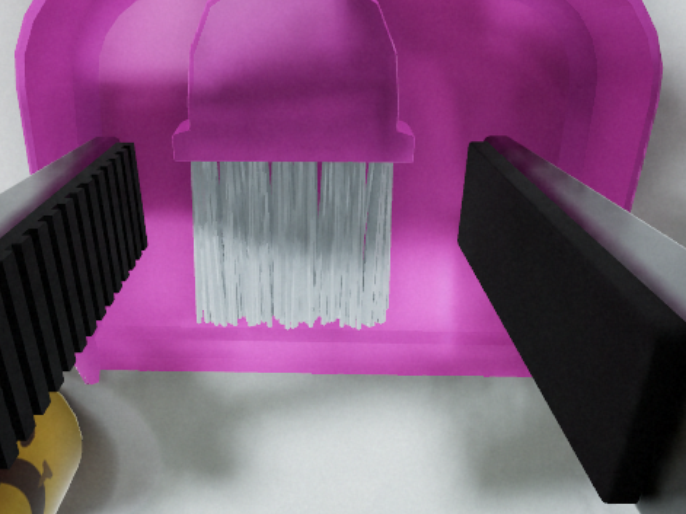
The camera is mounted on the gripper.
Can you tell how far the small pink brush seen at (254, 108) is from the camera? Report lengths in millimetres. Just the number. 118
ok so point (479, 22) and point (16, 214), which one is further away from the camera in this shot point (479, 22)
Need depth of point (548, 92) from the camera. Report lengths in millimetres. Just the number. 135
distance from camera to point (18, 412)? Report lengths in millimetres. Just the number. 60
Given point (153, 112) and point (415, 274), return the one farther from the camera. point (415, 274)
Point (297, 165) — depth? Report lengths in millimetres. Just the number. 127
